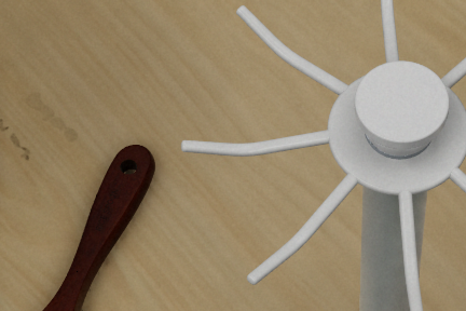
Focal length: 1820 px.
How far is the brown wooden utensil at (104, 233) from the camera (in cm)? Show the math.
True size ≈ 1.9 cm
Edge pixels: (85, 224), (117, 240)
Size in pixels = √((117 − 85)² + (240 − 224)²) = 36 px
Depth = focal length × true size / size in pixels = 1820 × 1.9 / 36 = 96.1 cm
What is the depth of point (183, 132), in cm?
100.2
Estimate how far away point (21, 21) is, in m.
1.038
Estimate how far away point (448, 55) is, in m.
1.020
